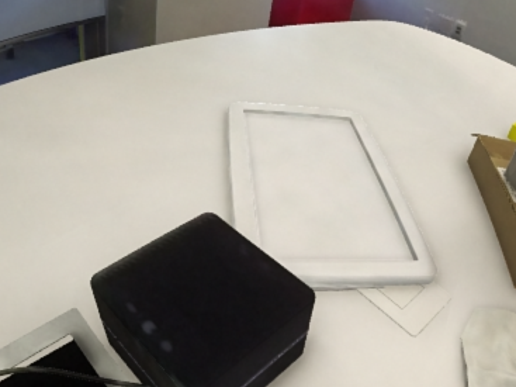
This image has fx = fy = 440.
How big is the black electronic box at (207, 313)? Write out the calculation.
Actual span ≈ 13.5 cm
Edge pixels: (147, 243), (268, 384)
Span in the image = √((268 - 147)² + (384 - 243)²) = 186 px
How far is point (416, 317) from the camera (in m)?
0.40
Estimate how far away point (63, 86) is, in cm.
61.2
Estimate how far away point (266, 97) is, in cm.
65.8
